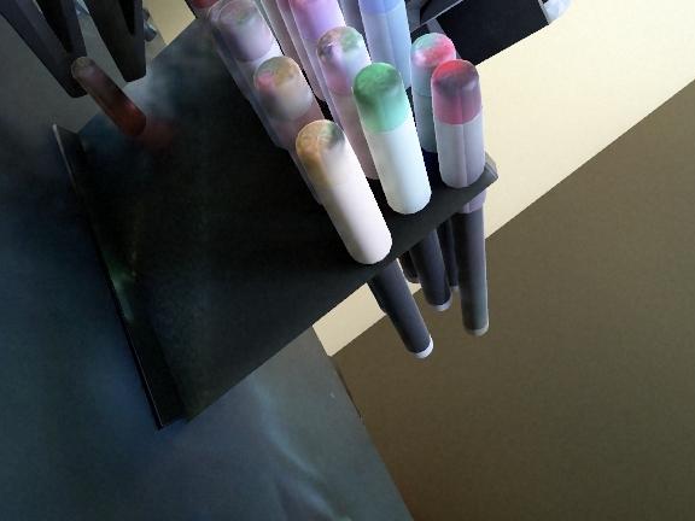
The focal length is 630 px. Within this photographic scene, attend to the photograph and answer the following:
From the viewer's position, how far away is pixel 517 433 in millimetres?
1395

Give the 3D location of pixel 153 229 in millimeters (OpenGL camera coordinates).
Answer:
(-71, 11, -231)

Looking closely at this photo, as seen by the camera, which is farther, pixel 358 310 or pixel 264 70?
pixel 358 310

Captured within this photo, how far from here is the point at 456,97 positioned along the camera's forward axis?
0.15 m

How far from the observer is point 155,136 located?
246 millimetres

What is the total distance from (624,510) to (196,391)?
4.232 ft

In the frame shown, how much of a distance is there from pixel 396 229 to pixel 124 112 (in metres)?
0.12

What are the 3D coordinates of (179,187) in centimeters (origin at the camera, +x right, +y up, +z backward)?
(-6.2, 2.7, -23.1)

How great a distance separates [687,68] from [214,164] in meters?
1.61

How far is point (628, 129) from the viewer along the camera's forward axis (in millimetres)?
1531

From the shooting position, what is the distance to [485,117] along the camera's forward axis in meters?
1.74

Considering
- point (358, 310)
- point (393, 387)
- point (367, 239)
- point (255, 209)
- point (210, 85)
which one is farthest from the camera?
point (358, 310)

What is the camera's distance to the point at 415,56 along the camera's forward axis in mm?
156

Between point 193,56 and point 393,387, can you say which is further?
point 393,387

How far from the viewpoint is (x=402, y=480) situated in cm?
148.4

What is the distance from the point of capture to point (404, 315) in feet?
0.71

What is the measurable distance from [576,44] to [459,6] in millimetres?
1542
